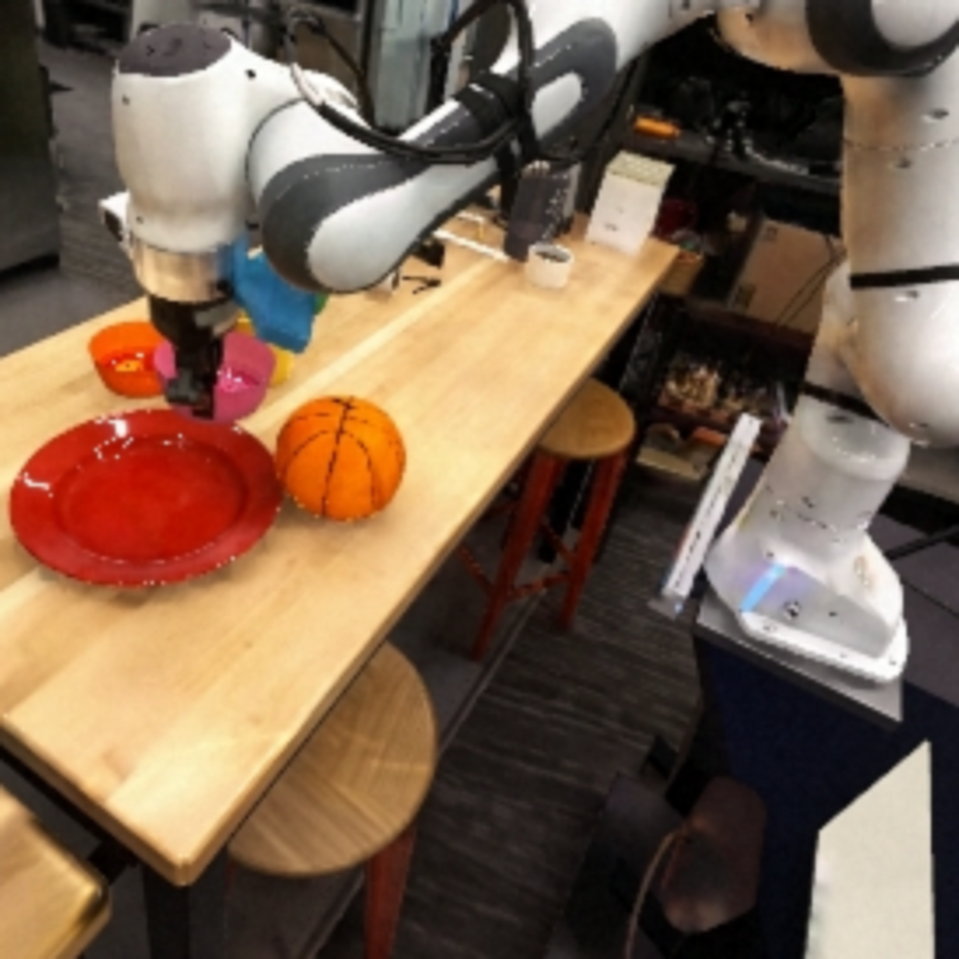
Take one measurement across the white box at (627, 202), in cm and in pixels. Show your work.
Physical size ≈ 20.3 cm
Edges: (613, 248), (643, 157)
Apparent size = √((643 - 613)² + (248 - 157)²) = 96 px
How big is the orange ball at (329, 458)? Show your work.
Physical size ≈ 13.5 cm
Edges: (273, 458), (406, 458)
Apparent size = 406 - 273 = 133 px
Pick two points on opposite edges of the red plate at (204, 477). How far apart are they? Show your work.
Physical size ≈ 25.6 cm
Edges: (10, 498), (282, 498)
Apparent size = 282 - 10 = 272 px
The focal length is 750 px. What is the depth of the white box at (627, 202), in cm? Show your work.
Depth = focal length · physical size / apparent size = 750 · 20.3 / 96 = 158.6 cm
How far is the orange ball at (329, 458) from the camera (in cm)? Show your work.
Depth = focal length · physical size / apparent size = 750 · 13.5 / 133 = 76.1 cm
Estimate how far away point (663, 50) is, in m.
2.128
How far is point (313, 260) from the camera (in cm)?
46.6
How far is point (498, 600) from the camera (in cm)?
172.5
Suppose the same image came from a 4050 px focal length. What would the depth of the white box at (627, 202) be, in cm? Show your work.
Depth = focal length · physical size / apparent size = 4050 · 20.3 / 96 = 856.4 cm
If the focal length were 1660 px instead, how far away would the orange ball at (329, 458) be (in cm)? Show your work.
Depth = focal length · physical size / apparent size = 1660 · 13.5 / 133 = 168.5 cm
